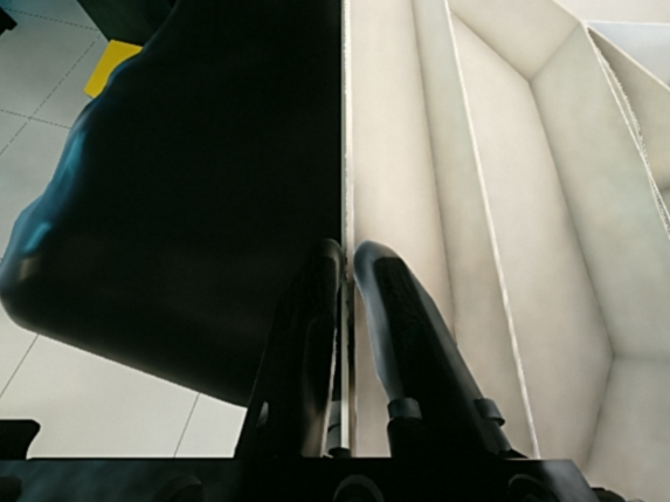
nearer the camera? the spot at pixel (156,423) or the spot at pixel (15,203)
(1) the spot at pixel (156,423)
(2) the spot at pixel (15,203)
1
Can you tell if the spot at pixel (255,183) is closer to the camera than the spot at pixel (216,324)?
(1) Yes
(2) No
2
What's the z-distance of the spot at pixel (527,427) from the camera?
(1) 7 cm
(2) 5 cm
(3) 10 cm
1
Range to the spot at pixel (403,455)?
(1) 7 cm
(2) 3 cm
2
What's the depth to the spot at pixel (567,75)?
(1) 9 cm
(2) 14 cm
2
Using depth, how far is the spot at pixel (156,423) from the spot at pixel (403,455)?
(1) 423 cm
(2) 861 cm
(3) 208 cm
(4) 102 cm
4
